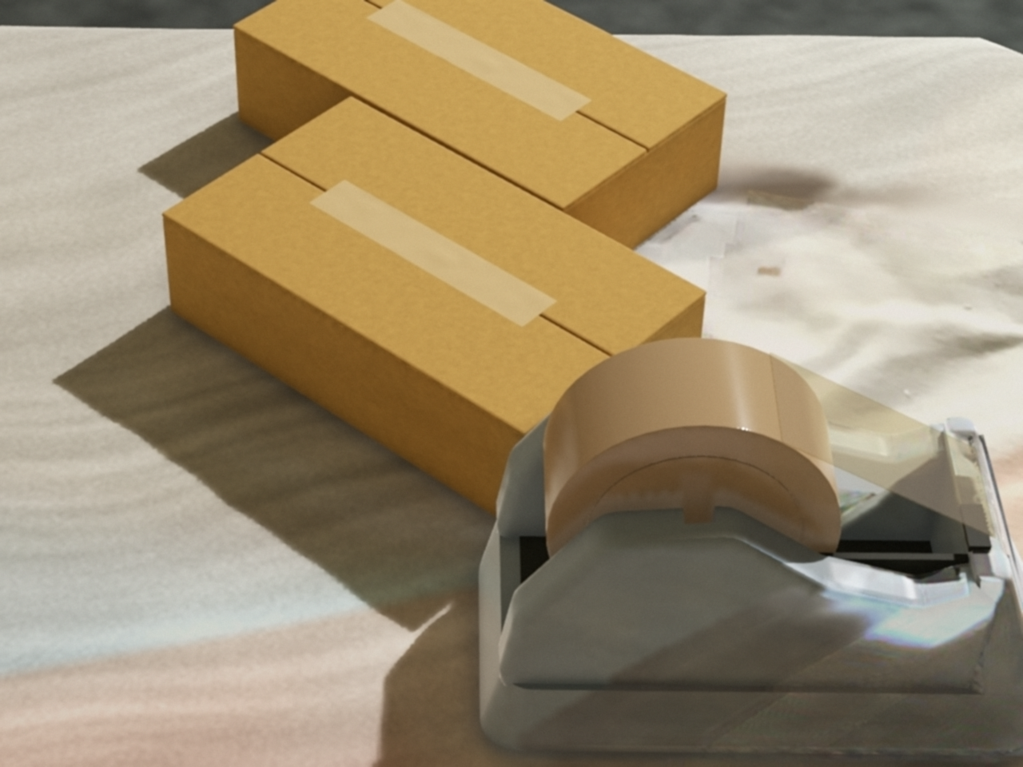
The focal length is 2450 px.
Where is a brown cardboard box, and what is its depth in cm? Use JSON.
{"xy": [439, 243], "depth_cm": 102.6}
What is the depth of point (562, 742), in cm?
89.1
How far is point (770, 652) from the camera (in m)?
0.870
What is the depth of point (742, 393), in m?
0.843
